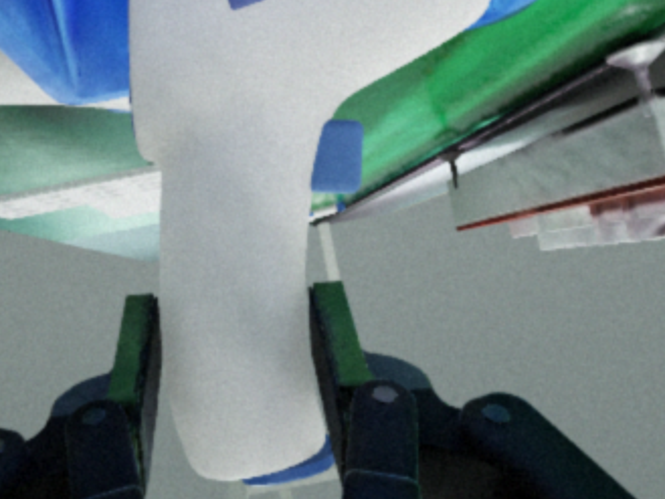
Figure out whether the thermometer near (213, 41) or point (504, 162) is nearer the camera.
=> The thermometer near (213, 41)
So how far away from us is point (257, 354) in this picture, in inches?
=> 5.7 inches
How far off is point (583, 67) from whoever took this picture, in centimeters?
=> 72.7 centimeters
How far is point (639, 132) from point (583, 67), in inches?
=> 4.4 inches
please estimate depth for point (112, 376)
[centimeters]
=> 12.4 centimeters
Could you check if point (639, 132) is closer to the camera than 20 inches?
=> Nope
